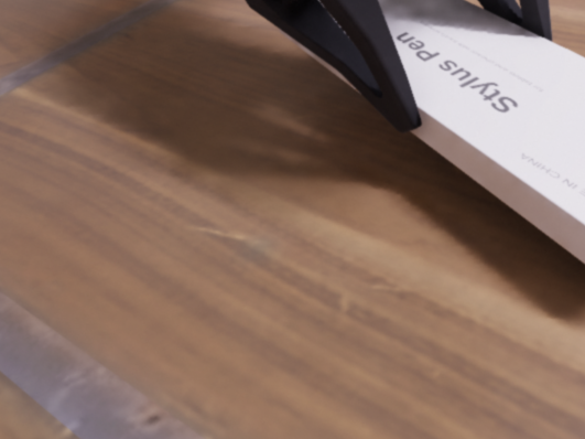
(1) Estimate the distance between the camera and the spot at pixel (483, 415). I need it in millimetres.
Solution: 167 mm
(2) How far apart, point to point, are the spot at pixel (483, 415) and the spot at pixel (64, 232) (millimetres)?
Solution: 168 mm
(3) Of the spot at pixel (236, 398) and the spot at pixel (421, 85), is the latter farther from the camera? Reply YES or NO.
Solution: YES
